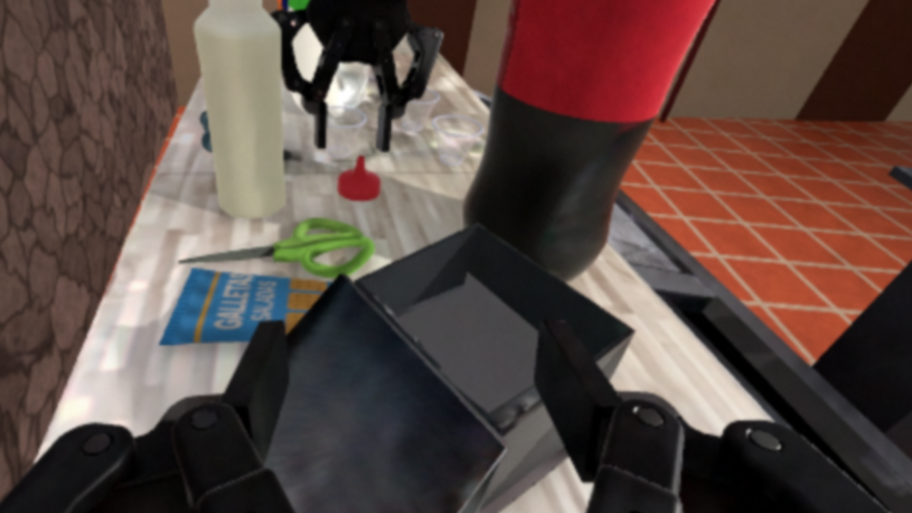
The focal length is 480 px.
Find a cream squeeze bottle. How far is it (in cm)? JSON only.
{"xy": [257, 172], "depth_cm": 36.2}
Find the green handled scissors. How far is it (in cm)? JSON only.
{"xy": [297, 249], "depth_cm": 34.5}
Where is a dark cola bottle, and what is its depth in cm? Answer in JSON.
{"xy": [631, 10], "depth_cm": 22.5}
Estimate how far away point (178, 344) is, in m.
0.274
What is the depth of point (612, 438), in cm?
8.7
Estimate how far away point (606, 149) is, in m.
0.271
